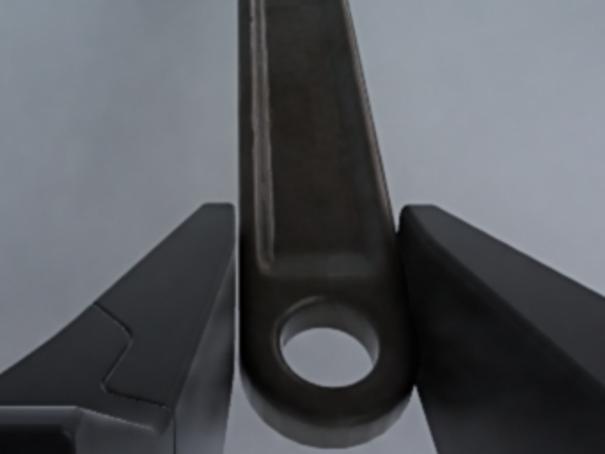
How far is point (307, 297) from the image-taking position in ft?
0.33

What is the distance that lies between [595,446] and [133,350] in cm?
3.5

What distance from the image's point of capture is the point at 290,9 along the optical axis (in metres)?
0.14

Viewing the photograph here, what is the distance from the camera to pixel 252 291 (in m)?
0.10

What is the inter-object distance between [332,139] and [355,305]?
29 mm

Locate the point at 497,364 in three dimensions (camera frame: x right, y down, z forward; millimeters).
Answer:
(17, 12, 78)

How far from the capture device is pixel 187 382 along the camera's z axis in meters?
0.06

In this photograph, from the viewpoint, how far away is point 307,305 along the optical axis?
0.10 meters

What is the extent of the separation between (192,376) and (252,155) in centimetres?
5.4

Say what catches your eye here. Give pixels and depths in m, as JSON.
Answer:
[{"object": "dark adjustable wrench", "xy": [313, 233], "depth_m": 0.109}]

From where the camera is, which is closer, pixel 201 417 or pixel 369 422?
pixel 201 417

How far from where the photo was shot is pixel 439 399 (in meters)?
0.09

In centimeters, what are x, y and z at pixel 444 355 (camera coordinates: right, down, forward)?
(1.5, 1.4, 9.1)

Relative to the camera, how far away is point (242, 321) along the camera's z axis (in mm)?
98

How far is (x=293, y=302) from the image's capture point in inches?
3.92

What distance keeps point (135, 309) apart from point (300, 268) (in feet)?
0.11
